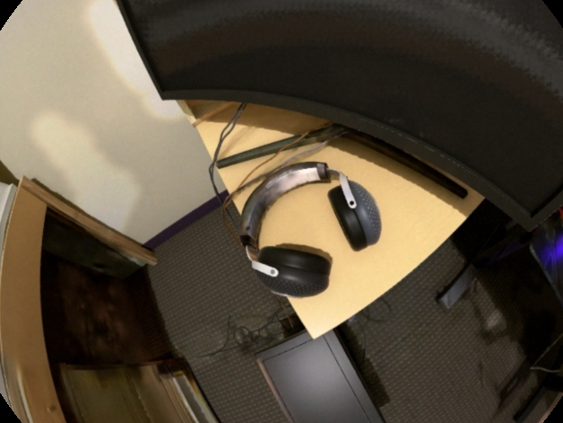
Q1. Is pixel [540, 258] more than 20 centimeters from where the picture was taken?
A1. yes

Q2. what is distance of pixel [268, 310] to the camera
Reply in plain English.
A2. Pixel [268, 310] appears at a camera distance of 105.1 centimeters.

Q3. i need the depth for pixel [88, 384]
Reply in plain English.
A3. Pixel [88, 384] appears at a camera distance of 39.3 centimeters.

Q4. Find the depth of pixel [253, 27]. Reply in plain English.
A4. Pixel [253, 27] lies at roughly 24.1 centimeters from the camera.

